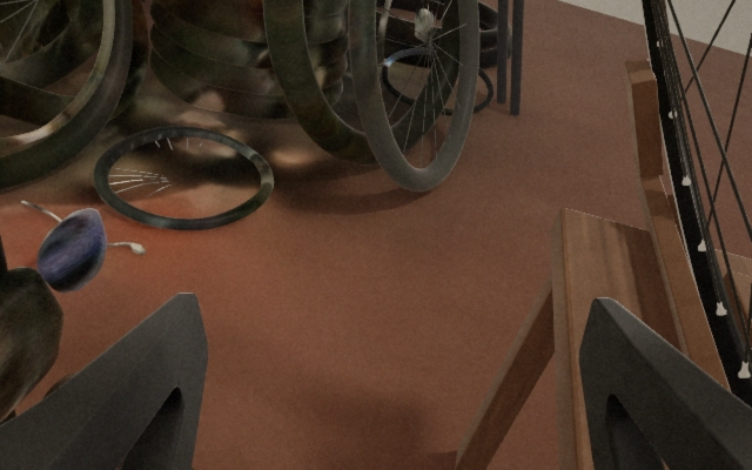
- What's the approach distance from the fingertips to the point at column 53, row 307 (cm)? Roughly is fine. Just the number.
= 19
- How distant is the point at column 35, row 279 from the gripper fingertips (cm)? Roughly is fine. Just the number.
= 32
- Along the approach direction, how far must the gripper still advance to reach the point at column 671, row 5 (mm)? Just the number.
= 260
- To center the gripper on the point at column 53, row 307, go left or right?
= left
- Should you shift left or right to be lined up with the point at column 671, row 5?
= right
